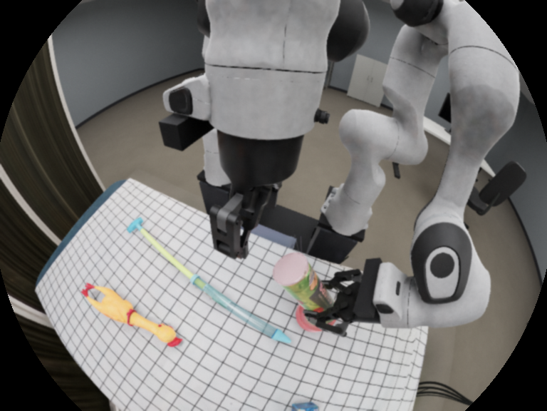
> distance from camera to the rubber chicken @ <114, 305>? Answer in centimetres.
33.3
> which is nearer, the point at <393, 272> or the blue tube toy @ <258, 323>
point at <393, 272>
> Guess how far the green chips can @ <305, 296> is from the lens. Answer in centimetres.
31.1
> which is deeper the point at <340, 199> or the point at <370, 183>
point at <340, 199>
